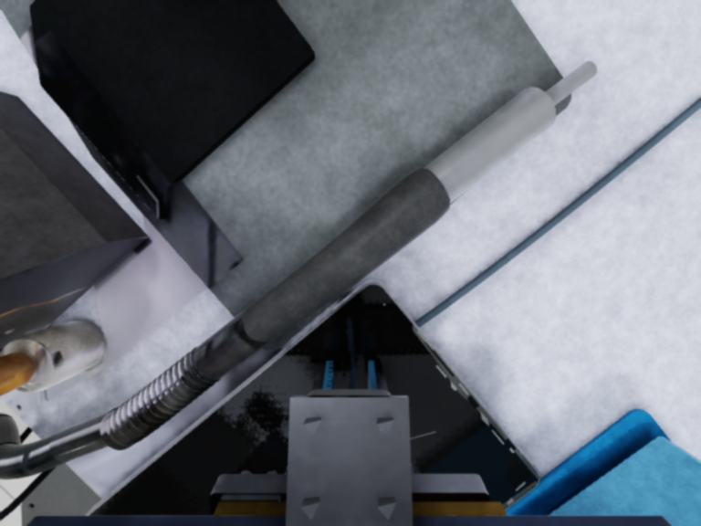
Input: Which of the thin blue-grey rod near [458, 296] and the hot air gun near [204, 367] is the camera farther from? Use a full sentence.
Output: Between the thin blue-grey rod near [458, 296] and the hot air gun near [204, 367], the one lying at greater depth is the thin blue-grey rod.
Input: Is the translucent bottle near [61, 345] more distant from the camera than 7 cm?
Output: Yes.
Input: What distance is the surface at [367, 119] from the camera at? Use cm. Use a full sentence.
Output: In camera coordinates, the surface at [367, 119] has a depth of 16.7 cm.
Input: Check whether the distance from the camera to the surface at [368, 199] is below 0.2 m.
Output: Yes.
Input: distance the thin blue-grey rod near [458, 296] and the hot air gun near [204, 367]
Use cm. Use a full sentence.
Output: The vector from the thin blue-grey rod near [458, 296] to the hot air gun near [204, 367] has a length of 14.5 cm.
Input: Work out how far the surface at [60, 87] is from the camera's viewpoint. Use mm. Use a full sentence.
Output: From the lens, the surface at [60, 87] is about 159 mm away.
